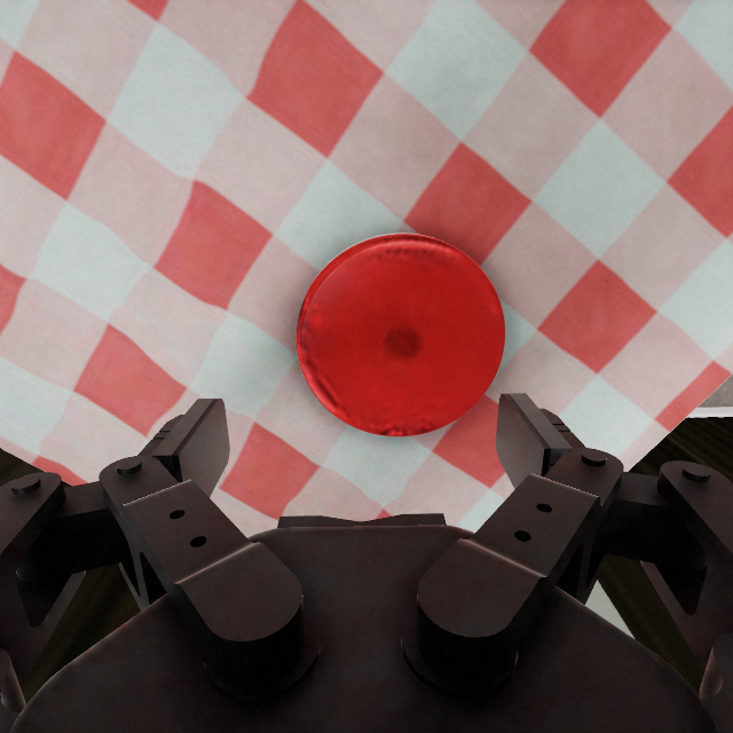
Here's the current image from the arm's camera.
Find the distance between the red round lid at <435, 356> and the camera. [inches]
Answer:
The red round lid at <435, 356> sits about 8.6 inches away.
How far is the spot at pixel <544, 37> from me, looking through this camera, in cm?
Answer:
Close to 18.9 centimetres.
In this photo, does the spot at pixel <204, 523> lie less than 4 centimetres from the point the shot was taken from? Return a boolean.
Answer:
false
